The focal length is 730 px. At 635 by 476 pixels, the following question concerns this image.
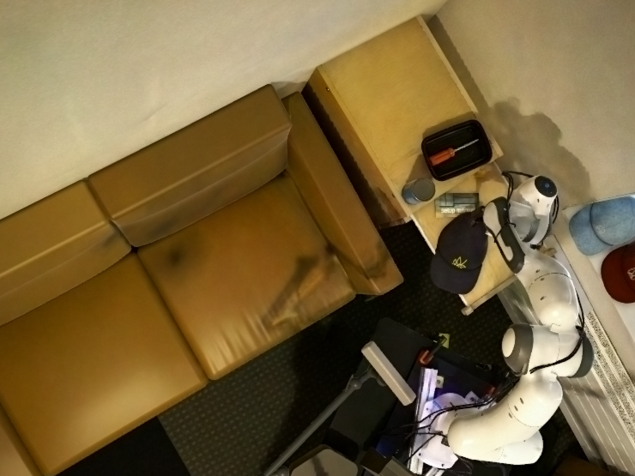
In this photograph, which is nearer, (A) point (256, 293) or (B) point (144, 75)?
(B) point (144, 75)

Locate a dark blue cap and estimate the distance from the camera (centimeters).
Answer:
[464,254], 231.7 centimeters

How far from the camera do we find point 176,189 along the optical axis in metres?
2.07

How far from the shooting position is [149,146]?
2049mm

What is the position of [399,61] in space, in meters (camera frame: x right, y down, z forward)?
(0.263, -0.568, 2.320)

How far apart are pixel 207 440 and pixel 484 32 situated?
182.9cm

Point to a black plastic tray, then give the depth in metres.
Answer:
(438, 144), 2.327 metres

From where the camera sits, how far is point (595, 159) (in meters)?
2.07

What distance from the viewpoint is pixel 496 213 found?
1.88 m

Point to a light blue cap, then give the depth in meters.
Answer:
(597, 217), 2.308 meters

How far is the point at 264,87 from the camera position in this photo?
83.04 inches

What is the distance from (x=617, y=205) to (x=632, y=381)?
2.271ft

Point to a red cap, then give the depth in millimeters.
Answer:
(632, 274), 2313 millimeters

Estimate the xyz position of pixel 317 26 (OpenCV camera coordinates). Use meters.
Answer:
(0.002, -0.516, 1.771)

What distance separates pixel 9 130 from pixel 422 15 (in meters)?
1.50

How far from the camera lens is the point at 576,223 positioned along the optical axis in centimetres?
233.1

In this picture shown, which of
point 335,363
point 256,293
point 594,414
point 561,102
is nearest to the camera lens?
point 561,102

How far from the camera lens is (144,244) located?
241.0 cm

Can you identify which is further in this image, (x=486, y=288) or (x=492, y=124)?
(x=492, y=124)

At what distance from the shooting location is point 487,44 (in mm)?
2276

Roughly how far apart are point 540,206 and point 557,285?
296 millimetres
